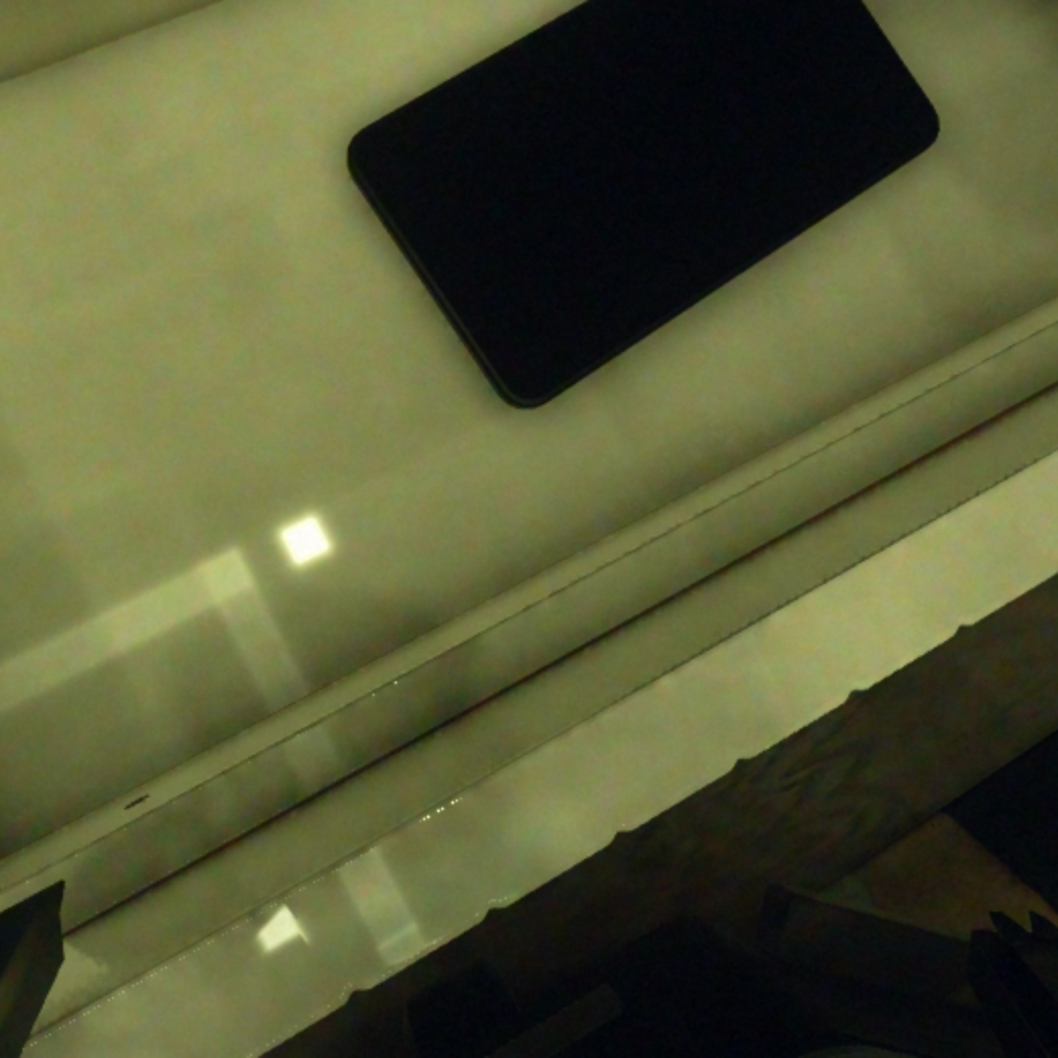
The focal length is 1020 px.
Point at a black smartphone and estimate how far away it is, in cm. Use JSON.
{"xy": [780, 82], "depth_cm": 28.9}
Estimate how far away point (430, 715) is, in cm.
19.8
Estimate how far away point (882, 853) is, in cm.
60.2
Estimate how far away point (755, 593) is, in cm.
17.5
